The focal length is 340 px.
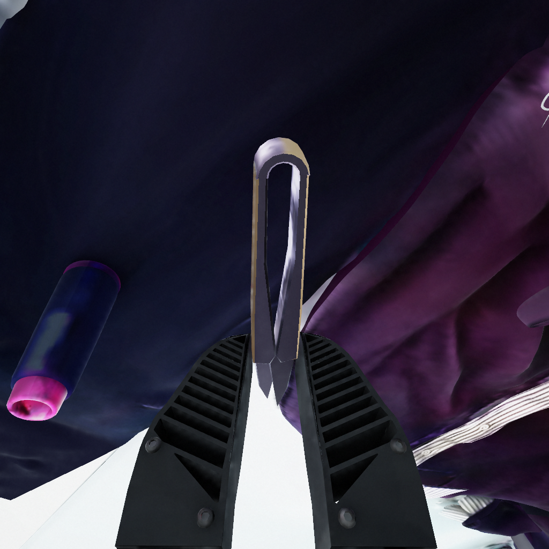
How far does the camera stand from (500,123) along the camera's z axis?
7.48 inches

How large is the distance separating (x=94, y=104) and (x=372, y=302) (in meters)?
0.241

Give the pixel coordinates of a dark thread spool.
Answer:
[53,380]

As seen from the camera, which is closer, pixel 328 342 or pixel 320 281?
pixel 328 342

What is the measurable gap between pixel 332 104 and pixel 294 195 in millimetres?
142

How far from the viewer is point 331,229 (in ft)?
0.815

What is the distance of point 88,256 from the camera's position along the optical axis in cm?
24.2

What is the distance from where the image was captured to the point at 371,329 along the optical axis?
296 millimetres

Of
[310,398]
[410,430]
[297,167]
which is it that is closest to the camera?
[297,167]

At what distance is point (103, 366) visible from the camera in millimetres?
318

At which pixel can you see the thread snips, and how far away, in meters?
(272, 353), 0.116 meters

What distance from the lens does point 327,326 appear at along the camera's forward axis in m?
0.309

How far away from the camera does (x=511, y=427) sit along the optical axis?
0.414 meters

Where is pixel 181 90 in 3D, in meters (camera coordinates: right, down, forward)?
(-0.051, -0.100, 0.185)

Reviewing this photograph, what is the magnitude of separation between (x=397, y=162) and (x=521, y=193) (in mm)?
78

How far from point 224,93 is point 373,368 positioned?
269 mm

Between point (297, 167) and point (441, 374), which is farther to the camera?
point (441, 374)

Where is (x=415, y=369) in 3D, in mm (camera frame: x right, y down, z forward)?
(138, 92, 332)

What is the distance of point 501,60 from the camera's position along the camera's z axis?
0.182 meters
